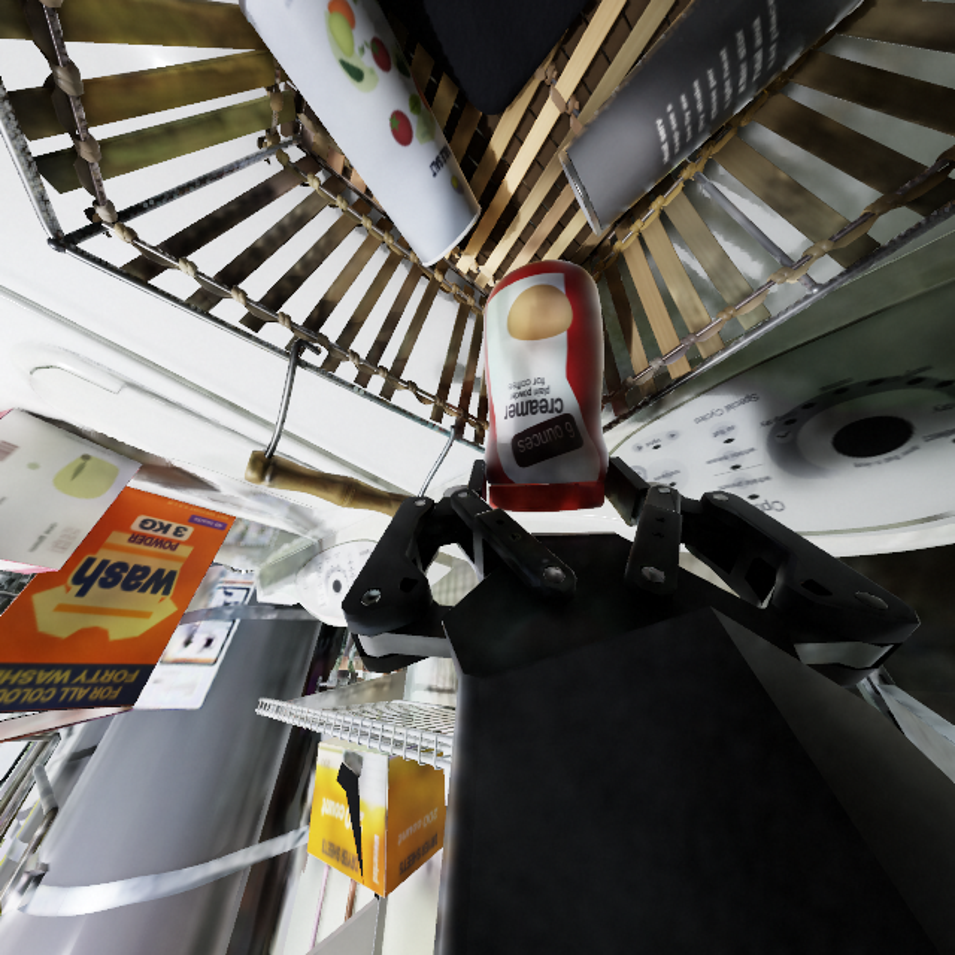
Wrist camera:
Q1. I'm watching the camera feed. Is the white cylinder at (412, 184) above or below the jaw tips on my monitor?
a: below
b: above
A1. b

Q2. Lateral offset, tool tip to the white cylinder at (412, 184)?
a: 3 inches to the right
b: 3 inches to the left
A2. b

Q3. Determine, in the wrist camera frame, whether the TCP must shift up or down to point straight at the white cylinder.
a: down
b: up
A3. b

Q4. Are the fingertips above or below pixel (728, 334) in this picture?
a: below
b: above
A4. a

